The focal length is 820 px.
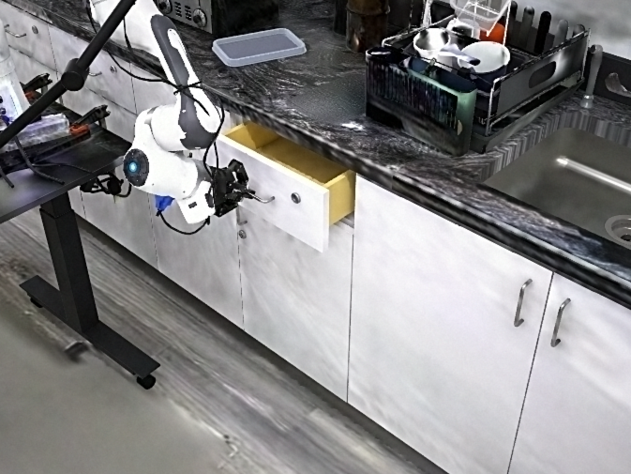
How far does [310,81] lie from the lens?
6.472 feet

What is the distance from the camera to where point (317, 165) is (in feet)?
6.409

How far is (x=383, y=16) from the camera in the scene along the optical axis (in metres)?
2.052

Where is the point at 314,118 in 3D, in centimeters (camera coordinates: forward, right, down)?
(182.4, -0.2, -26.5)

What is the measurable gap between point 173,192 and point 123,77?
30.15 inches

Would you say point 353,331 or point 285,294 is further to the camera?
point 285,294

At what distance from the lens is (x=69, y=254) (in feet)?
7.339

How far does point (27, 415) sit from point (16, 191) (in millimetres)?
776

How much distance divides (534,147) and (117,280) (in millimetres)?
1497

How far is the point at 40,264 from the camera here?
9.168 feet

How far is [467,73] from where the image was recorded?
5.345ft

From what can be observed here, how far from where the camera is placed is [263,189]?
5.964 ft

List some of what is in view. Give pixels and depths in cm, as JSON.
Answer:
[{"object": "plastic container lid", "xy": [284, 38], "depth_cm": 216.7}, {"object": "clear food tub", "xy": [488, 3], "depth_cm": 172.4}, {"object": "dish rack", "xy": [555, 79], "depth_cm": 180.0}, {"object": "brown translucent cylinder", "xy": [374, 18], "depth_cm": 203.9}, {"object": "cutlery caddy", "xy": [428, 100], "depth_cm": 164.7}]

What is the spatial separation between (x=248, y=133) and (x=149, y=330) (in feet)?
2.822

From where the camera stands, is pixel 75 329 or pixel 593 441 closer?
pixel 593 441

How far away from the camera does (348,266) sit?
1896 millimetres

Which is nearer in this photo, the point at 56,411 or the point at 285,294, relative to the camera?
the point at 285,294

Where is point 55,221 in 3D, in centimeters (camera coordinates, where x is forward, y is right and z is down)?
(215.5, -68.7, -4.0)
